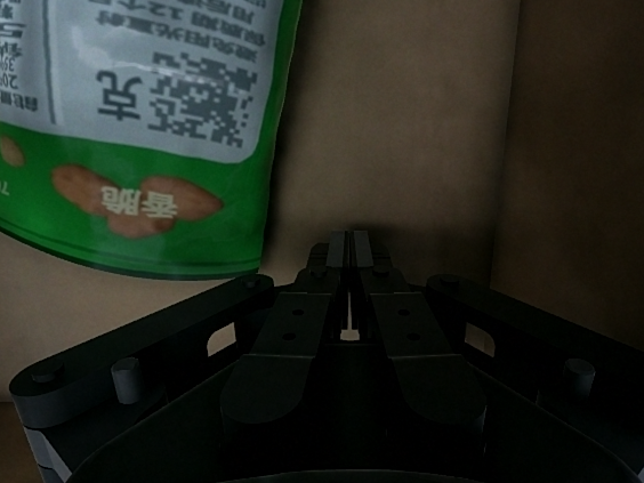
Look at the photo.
The TCP must translate sideways to align with the spot at pixel (15, 287), by 14 centimetres to the left.
In the gripper's frame, the spot at pixel (15, 287) sits relative to its pointing line, up or down, at 2 centimetres down.
